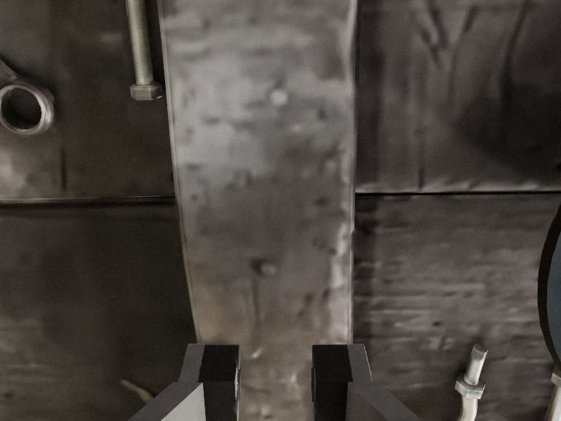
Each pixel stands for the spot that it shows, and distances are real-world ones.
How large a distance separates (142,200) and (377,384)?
0.449ft

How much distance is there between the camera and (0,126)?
0.22 m

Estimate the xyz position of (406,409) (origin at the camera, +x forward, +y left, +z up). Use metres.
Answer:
(0.128, -0.030, -0.047)

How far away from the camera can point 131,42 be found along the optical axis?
19.9 centimetres

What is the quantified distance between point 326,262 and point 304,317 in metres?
0.03

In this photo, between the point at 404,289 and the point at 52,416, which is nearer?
the point at 404,289

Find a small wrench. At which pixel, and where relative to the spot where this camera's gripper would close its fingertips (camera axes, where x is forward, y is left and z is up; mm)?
[47, 120], offset (52, 89, 78)

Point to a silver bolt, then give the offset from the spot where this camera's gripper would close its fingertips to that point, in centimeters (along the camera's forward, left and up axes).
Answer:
(472, 388), offset (9.7, -9.2, -4.0)

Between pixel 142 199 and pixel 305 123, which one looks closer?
pixel 305 123

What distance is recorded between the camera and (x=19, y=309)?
0.845 ft

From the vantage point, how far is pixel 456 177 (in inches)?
8.89

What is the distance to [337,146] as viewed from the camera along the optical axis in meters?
0.20

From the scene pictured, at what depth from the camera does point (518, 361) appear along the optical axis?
0.864ft

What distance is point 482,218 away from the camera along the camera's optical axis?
0.23m

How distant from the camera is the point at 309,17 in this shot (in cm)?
18.2

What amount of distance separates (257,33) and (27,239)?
0.14m

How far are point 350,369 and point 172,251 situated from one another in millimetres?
123

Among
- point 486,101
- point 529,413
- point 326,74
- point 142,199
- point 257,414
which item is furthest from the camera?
point 529,413

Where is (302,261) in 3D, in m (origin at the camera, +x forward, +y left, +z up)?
(0.219, -0.009, -0.021)
